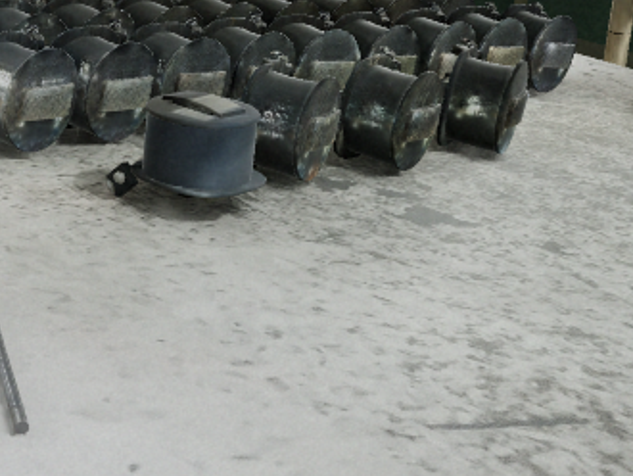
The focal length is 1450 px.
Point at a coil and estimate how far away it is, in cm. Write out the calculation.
Location: (187, 139)
Edge pixels: (184, 197), (191, 92)
Span in pixels = sqrt((191 - 184)**2 + (197 - 92)**2) = 105 px
True span ~ 3.0 cm
Distance from the camera = focal length * true span / span in pixels = 1450 * 3.0 / 105 = 41.4 cm
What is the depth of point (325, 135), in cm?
42.6
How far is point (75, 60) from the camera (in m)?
0.44
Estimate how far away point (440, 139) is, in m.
0.48
